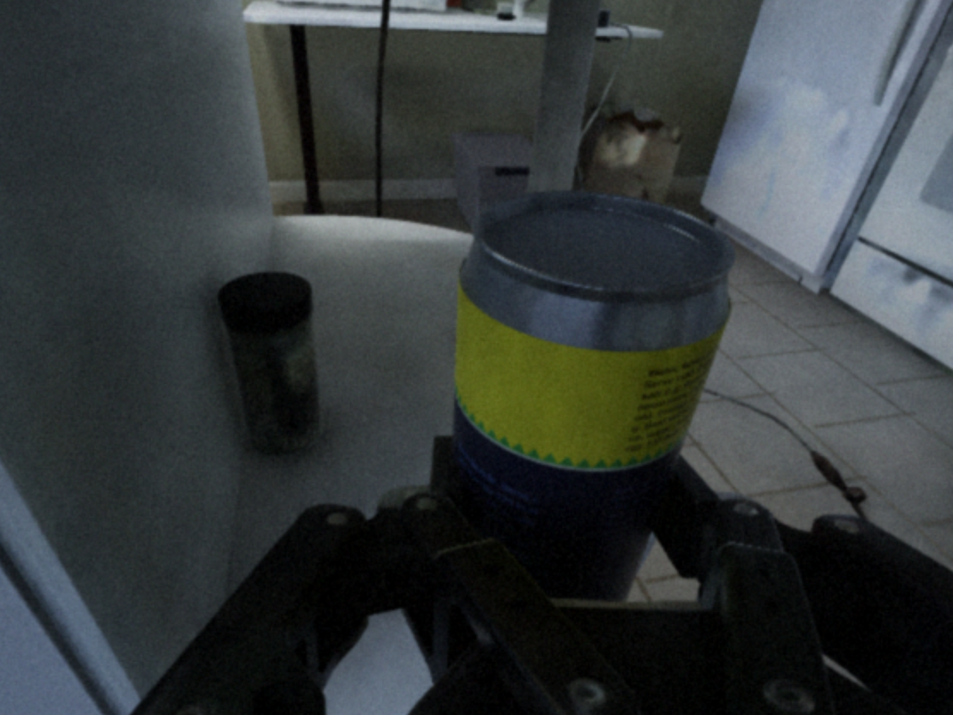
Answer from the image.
How much jaw opening does the small jar seen at (269, 364) require?
=> 4.1 cm
What depth does the camera see the small jar seen at (269, 364) at?
=> 27.8 cm
I need the length of the small jar seen at (269, 364).
=> 9.8 cm
